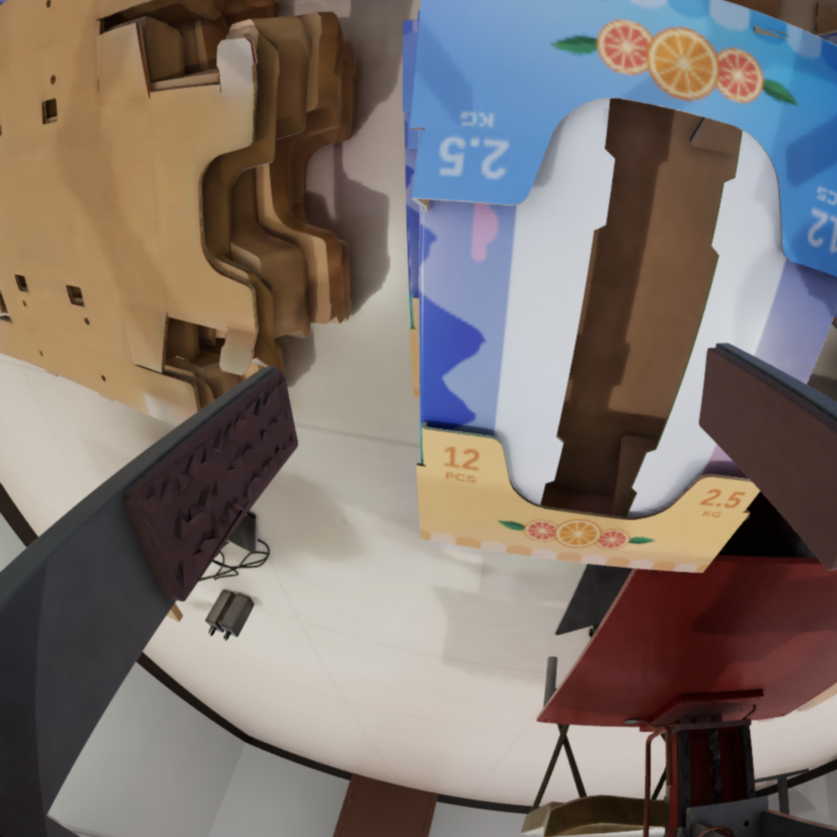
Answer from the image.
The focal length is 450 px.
In gripper coordinates, the offset from the fingertips to the point at 689,216 is 0.140 m to the right, 0.056 m up and 0.210 m forward.
On the wrist cam picture, the point at 609,622 is away from where the fingers aim, vertically, by 0.350 m down.
The point at 609,622 appears at a camera distance of 0.435 m.
